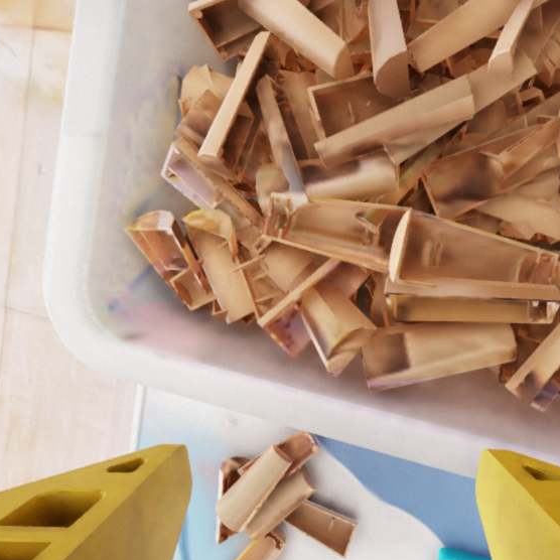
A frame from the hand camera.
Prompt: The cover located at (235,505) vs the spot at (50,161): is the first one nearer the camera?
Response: Yep

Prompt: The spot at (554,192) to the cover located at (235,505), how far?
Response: Approximately 22.1 centimetres

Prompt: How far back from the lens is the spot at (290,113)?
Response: Approximately 15.5 centimetres

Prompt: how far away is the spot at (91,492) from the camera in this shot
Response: Approximately 7.4 centimetres

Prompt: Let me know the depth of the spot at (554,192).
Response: Approximately 13.1 centimetres

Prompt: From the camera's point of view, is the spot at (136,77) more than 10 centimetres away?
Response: Yep

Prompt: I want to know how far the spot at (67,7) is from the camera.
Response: Approximately 91.6 centimetres

